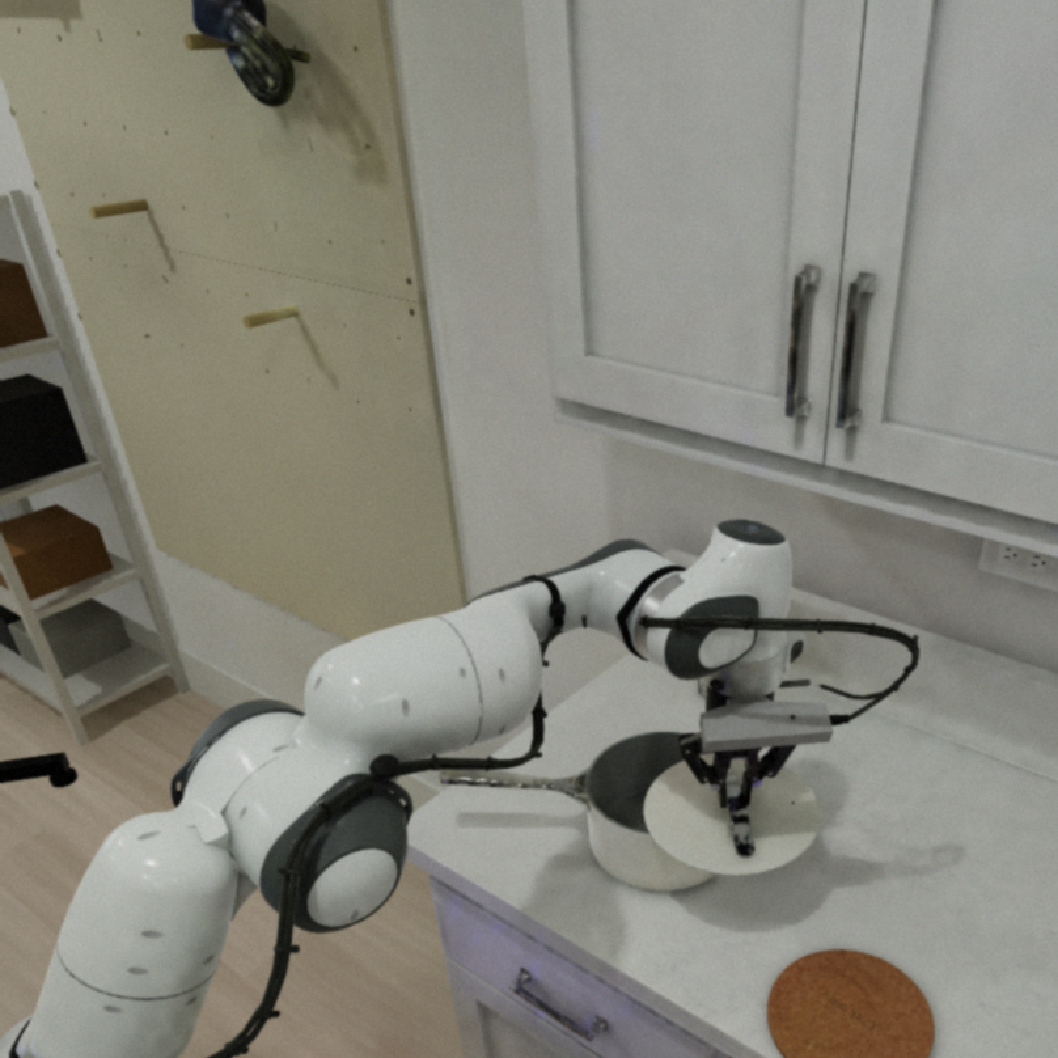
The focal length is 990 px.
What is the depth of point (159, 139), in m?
1.996
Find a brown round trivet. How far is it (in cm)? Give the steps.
Position in the image: (812, 1024)
Edges: (767, 1021), (933, 1021)
Size in the image = 933 − 767 = 166 px
Actual size ≈ 18.4 cm
Depth = focal length × actual size ÷ size in the image = 990 × 18.4 ÷ 166 = 109.7 cm
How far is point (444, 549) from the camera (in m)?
2.075
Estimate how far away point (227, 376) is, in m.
2.253
